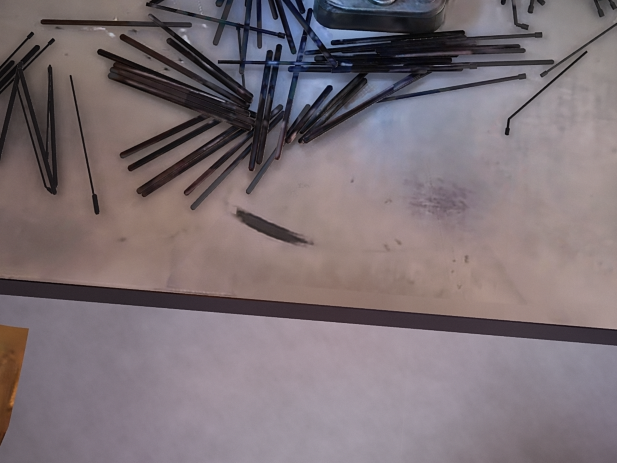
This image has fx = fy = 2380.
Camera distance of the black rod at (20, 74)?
161 centimetres
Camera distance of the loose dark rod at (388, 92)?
162 centimetres
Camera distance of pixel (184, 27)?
164 centimetres
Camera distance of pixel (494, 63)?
163 centimetres
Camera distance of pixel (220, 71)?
162 centimetres
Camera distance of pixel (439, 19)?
163 centimetres
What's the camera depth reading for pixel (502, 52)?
163 centimetres
